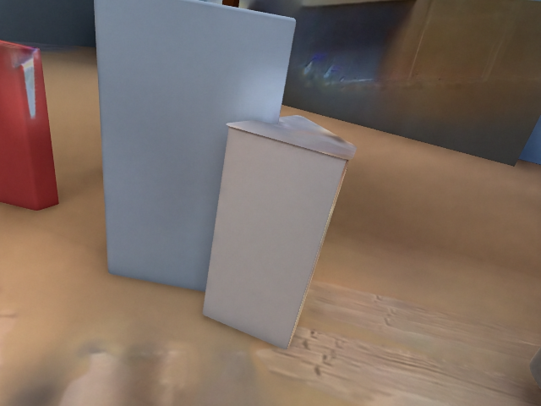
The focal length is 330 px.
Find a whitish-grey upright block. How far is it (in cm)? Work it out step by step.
Position in the image: (243, 291)
Opposite edges: (227, 325), (298, 116)
Apparent span = sqrt((298 - 227)^2 + (325 - 116)^2) = 221 px
True span: about 30.7 cm
Distance from the camera = focal length * true span / apparent span = 330 * 30.7 / 221 = 45.8 cm
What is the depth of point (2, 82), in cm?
55.5
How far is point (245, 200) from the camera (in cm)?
38.7
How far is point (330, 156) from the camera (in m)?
0.34
